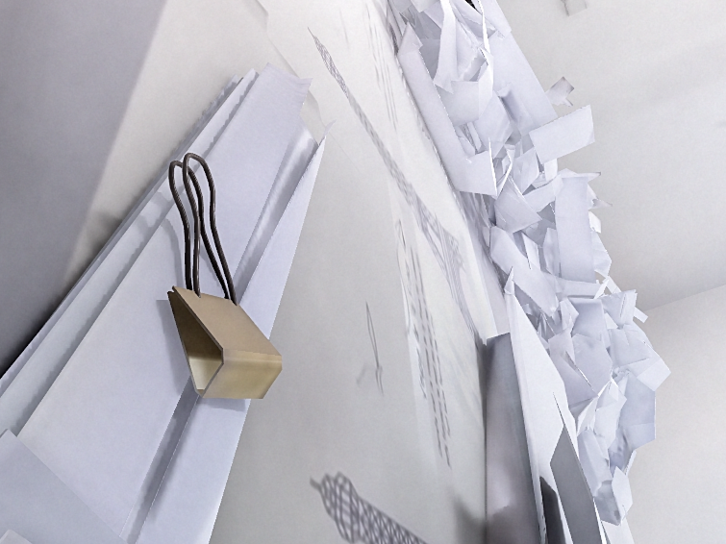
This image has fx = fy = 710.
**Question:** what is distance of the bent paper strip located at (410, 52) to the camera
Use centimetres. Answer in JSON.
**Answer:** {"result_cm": 72.5}

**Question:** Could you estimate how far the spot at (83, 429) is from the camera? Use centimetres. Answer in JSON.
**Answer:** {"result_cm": 11.7}

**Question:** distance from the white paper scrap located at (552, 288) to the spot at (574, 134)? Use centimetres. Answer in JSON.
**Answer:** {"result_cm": 21.0}

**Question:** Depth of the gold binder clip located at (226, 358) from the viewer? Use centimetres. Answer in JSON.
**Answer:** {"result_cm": 14.6}

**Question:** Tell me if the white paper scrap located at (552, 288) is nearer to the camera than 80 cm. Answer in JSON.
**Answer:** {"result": false}

